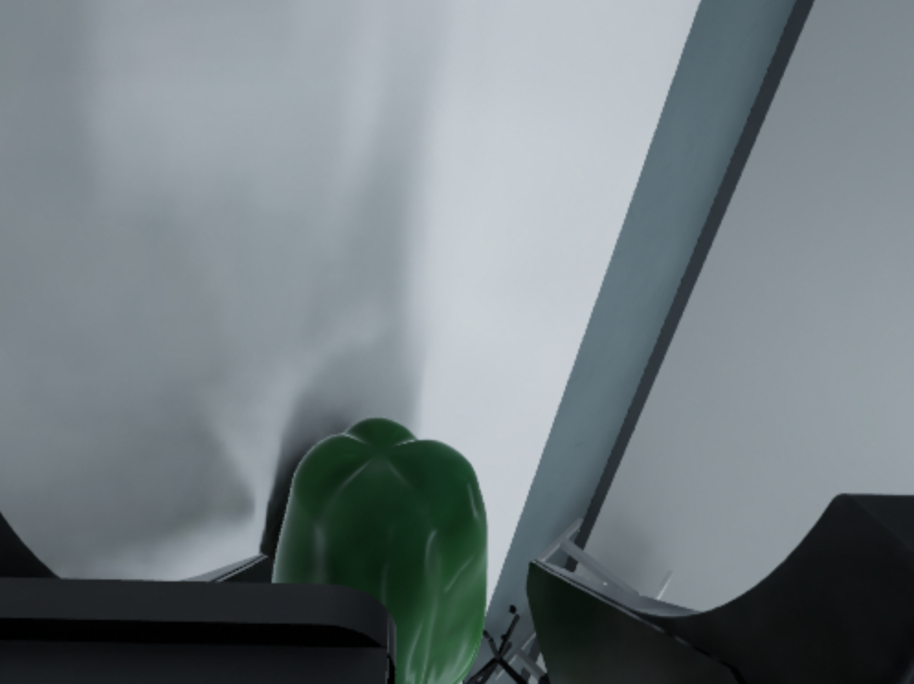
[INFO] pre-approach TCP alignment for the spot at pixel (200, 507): left 56 mm, then up 17 mm
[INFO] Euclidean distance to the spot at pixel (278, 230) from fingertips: 101 mm
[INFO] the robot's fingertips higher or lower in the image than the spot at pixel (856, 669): higher
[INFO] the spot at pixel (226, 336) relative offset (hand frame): left 43 mm, then up 69 mm, then forward 9 mm
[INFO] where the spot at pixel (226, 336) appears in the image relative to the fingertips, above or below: above
